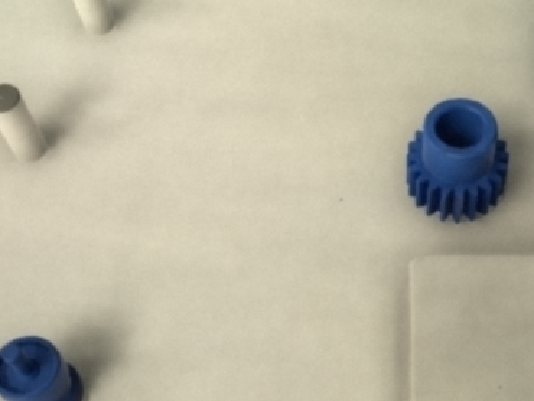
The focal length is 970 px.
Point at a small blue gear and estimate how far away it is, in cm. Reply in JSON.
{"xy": [448, 175], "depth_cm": 20.8}
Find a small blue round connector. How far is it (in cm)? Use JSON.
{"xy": [35, 394], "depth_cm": 18.5}
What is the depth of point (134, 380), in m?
0.202
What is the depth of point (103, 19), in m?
0.239
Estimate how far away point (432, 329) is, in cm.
19.2
